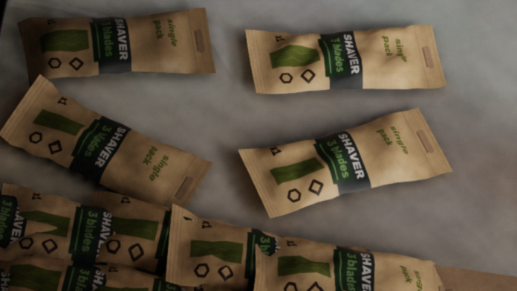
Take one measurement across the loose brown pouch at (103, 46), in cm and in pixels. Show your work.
Real size ≈ 15.0 cm
Opposite edges: (24, 52), (210, 38)
Size in the image = √((210 − 24)² + (52 − 38)²) = 187 px
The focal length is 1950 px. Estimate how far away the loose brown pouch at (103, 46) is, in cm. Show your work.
Depth = focal length × real size ÷ size in the image = 1950 × 15.0 ÷ 187 = 156.4 cm
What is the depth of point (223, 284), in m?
1.416
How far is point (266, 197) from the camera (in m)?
1.478
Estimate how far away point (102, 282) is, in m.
1.415
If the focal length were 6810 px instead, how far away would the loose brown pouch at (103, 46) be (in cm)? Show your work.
Depth = focal length × real size ÷ size in the image = 6810 × 15.0 ÷ 187 = 546.3 cm
